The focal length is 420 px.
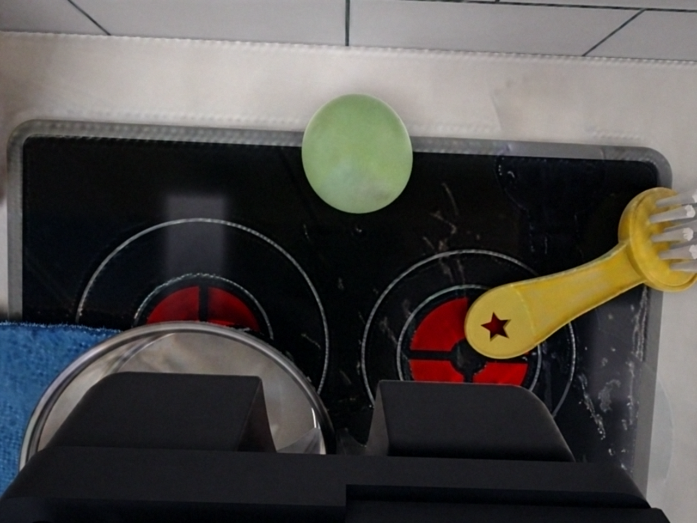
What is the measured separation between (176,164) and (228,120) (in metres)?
0.029

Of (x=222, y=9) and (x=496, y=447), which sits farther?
(x=222, y=9)

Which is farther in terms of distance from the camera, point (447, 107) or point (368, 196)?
point (447, 107)

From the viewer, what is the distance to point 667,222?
162 mm

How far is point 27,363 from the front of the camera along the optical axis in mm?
170

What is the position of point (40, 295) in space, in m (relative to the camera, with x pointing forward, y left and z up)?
(0.175, 0.130, -0.014)

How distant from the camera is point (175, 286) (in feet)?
0.575

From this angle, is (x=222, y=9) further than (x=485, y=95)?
No

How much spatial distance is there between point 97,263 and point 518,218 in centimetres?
17.8

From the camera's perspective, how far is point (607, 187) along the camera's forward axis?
0.174 m

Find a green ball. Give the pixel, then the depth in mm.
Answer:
(371, 172), 134 mm

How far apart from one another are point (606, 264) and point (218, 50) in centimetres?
17.8

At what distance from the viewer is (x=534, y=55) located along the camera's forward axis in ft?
0.572

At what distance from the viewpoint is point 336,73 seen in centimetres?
17.4

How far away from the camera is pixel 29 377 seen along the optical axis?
6.69 inches

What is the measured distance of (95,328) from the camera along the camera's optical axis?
0.578ft

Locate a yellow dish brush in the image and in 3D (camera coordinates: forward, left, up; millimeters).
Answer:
[667, 229], at (160, -123, 12)

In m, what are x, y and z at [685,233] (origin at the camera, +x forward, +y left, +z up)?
(0.146, -0.118, 0.010)

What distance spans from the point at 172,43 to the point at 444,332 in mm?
166
